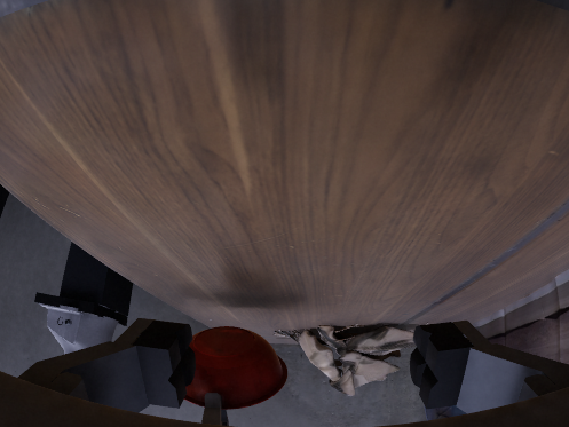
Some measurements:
Along the viewing direction, how far away is the spot at pixel (418,50)? Tell me briefly.
=> The spot at pixel (418,50) sits 0.11 m from the camera.
Not the pixel distance, the real one: how far is the spot at pixel (200,79) from the spot at pixel (418,50)? Use a full sentence.
=> The real-world distance between the spot at pixel (200,79) and the spot at pixel (418,50) is approximately 0.09 m.
What's the camera depth reading for the spot at pixel (398,44)? Use a full sentence.
=> The spot at pixel (398,44) has a depth from the camera of 0.11 m.
